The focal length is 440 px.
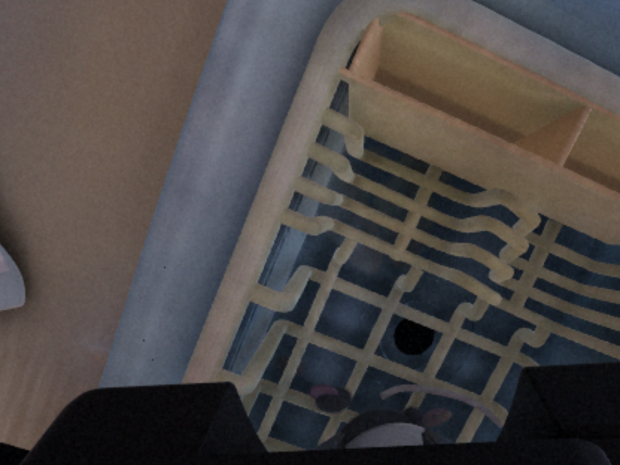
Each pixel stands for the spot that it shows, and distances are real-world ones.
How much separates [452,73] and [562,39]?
0.028 m

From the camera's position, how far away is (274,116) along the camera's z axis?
0.115 meters

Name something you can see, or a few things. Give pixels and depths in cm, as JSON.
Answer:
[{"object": "yellow dish rack", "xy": [450, 49], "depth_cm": 10.8}]

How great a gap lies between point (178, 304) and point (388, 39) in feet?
0.293

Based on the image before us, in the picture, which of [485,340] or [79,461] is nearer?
[79,461]

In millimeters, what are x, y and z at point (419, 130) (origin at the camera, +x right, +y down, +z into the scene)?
(30, -27, 118)

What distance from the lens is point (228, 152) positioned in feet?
0.383

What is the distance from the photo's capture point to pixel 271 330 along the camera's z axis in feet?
0.513

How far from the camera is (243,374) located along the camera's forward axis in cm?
12.1

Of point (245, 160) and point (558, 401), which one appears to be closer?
point (558, 401)

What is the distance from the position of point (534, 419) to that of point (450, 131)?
8.0cm

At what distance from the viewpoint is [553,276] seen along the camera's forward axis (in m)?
0.144

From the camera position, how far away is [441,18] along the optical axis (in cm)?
10.1

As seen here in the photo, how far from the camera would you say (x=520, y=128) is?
0.138 metres

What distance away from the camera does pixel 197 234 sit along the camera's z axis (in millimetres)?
120

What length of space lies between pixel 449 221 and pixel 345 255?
0.122 feet

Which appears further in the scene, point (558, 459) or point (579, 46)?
point (579, 46)

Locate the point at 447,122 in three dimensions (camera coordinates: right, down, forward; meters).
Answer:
(0.033, -0.026, 0.104)
